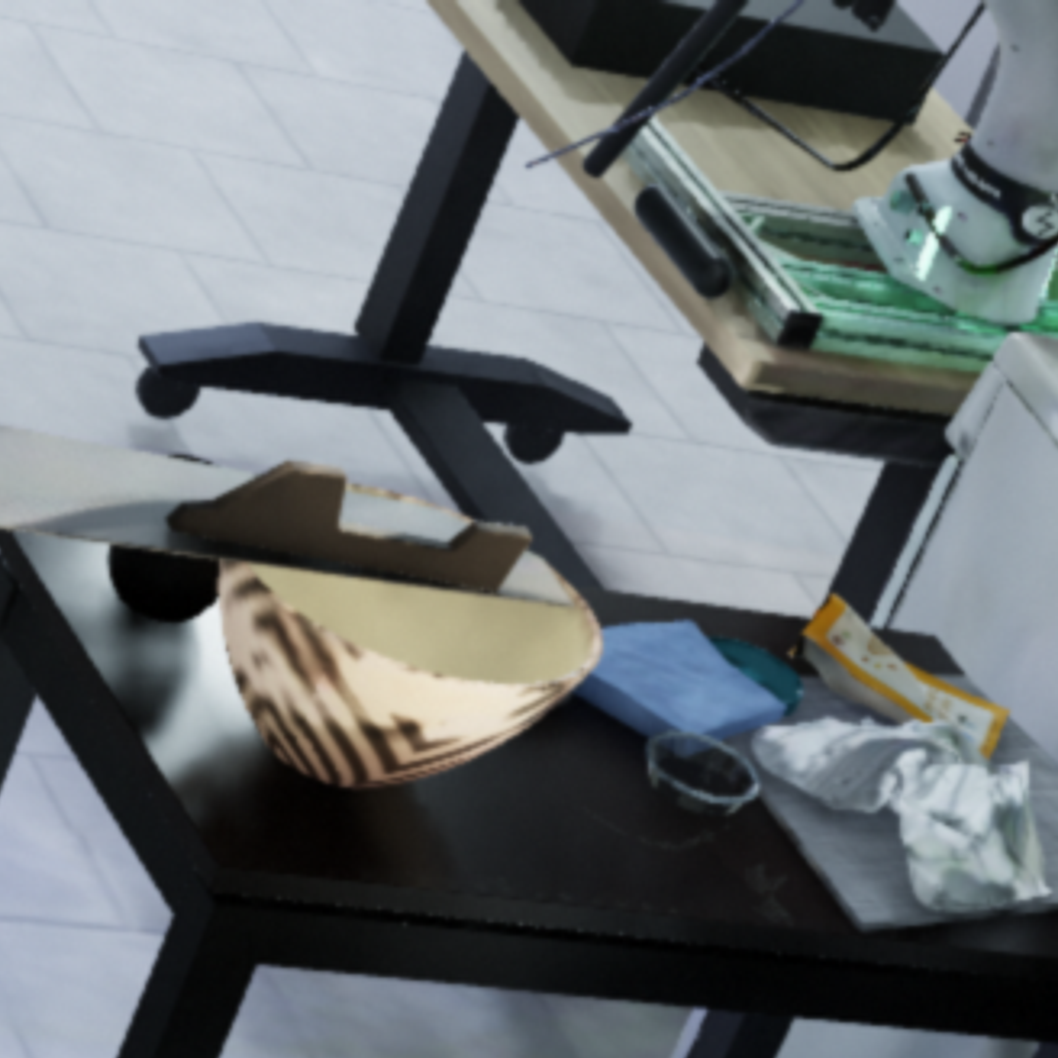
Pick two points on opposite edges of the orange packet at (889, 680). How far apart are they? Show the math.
Actual size ≈ 18.6 cm
Edges: (808, 626), (993, 749)
Size in pixels = √((993 - 808)² + (749 - 626)²) = 222 px
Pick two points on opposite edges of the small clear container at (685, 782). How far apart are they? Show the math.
Actual size ≈ 9.3 cm
Edges: (645, 755), (757, 792)
Size in pixels = √((757 - 645)² + (792 - 755)²) = 118 px
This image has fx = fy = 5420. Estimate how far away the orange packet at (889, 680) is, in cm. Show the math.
Depth = focal length × actual size / size in pixels = 5420 × 18.6 / 222 = 454.1 cm
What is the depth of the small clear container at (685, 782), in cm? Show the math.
Depth = focal length × actual size / size in pixels = 5420 × 9.3 / 118 = 427.2 cm
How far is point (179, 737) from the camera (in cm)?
403.7
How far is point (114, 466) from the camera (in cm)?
400.7
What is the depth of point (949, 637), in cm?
493.6
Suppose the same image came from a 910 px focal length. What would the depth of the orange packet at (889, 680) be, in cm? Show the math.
Depth = focal length × actual size / size in pixels = 910 × 18.6 / 222 = 76.2 cm
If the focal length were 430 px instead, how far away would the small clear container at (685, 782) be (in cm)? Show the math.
Depth = focal length × actual size / size in pixels = 430 × 9.3 / 118 = 33.9 cm
